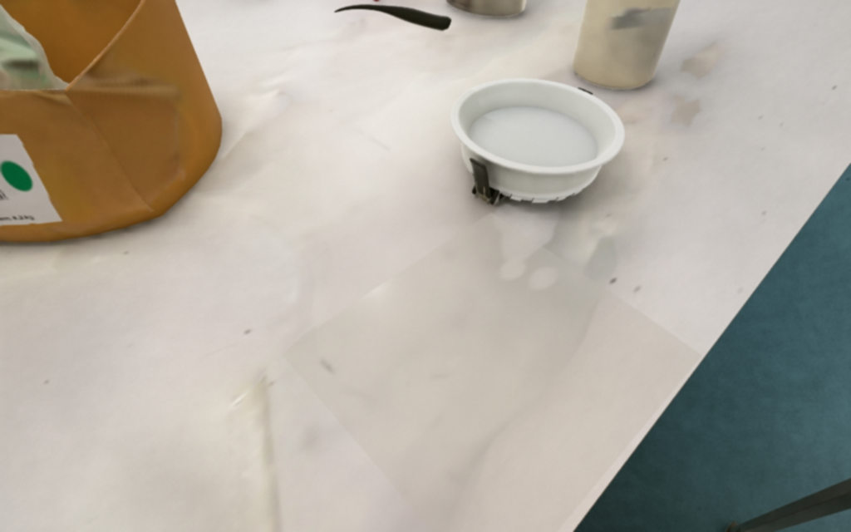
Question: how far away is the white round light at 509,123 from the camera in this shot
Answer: 554 millimetres

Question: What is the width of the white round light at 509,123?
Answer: 152 millimetres

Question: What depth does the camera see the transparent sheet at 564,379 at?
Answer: 371 millimetres

